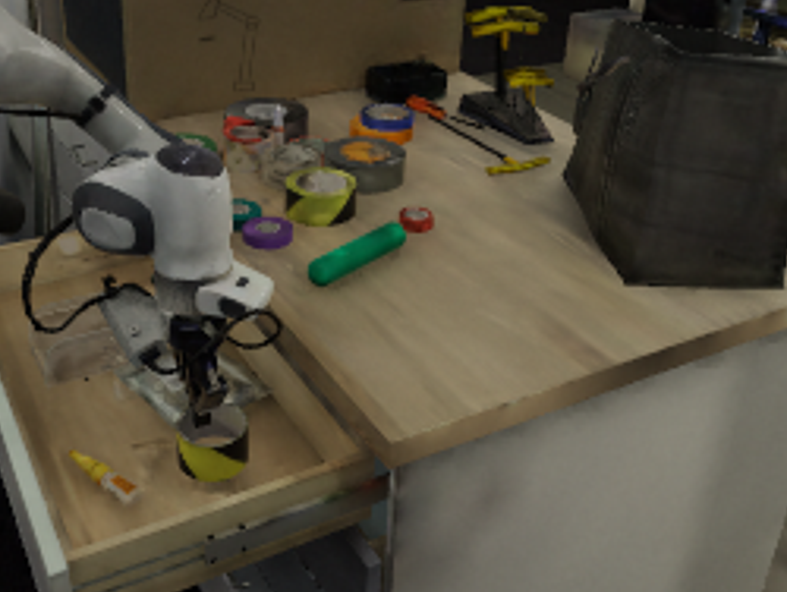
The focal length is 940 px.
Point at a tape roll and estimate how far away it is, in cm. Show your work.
Position in the image: (190, 458)
Opposite edges: (177, 442), (247, 442)
Apparent size = 247 - 177 = 70 px
Actual size: about 8.2 cm
Distance = focal length * actual size / apparent size = 940 * 8.2 / 70 = 110.1 cm
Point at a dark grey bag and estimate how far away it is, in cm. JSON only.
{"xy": [690, 159], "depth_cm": 122.3}
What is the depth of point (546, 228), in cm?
143.0
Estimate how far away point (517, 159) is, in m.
1.671
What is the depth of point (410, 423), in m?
1.010
